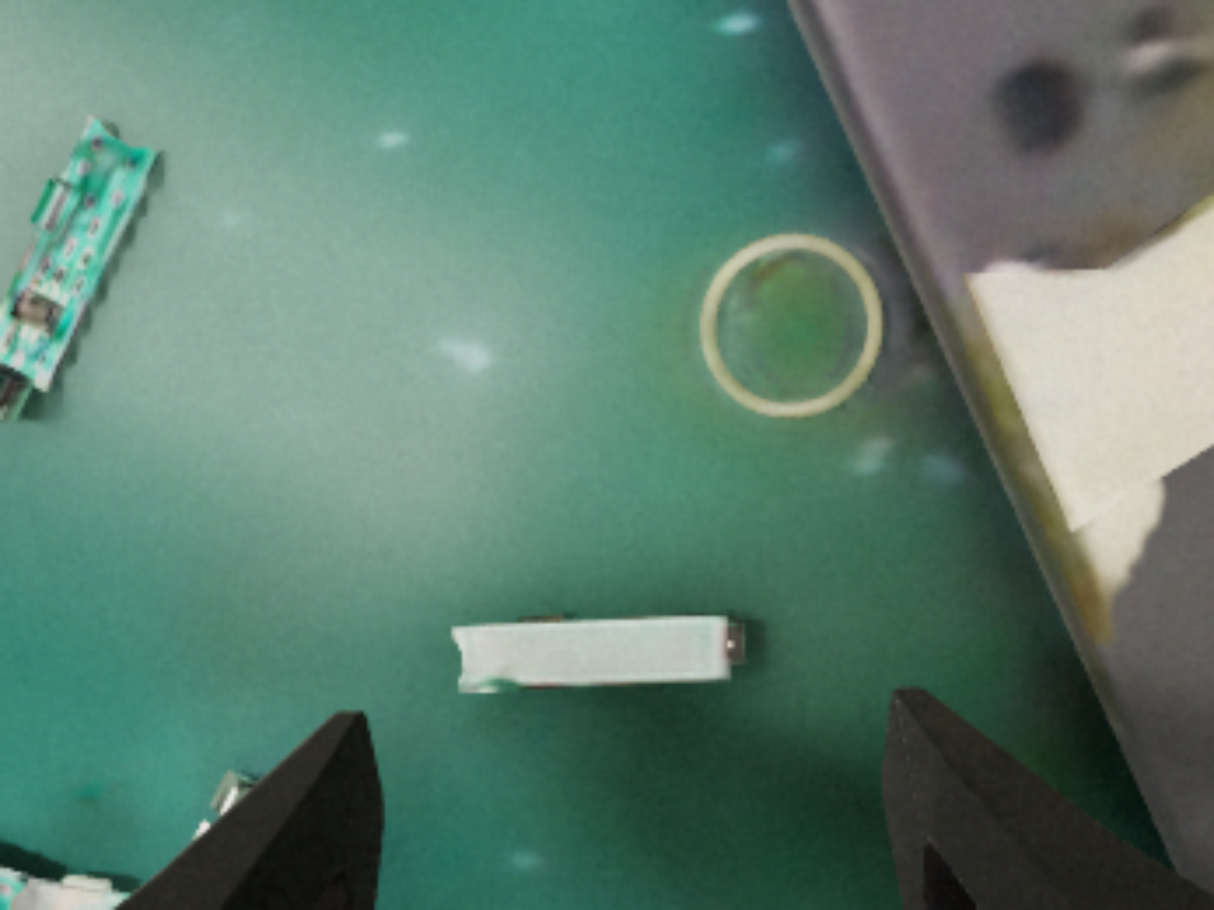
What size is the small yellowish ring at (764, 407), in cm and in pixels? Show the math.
Actual size ≈ 2.2 cm
Edge pixels: (790, 234), (790, 420)
Size in pixels = 420 − 234 = 186 px
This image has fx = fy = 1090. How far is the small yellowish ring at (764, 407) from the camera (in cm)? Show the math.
Distance from the camera = focal length × actual size / size in pixels = 1090 × 2.2 / 186 = 12.9 cm
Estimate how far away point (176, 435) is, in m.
0.134
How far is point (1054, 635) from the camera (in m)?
0.144
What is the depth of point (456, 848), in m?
0.146
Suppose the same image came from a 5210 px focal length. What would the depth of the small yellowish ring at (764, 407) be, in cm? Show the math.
Distance from the camera = focal length × actual size / size in pixels = 5210 × 2.2 / 186 = 61.6 cm
